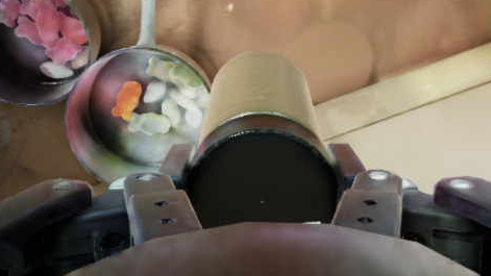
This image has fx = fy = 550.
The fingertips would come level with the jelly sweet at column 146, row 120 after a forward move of 15 cm.
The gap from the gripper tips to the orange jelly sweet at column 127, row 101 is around 17 cm.
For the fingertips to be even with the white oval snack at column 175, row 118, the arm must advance 16 cm.
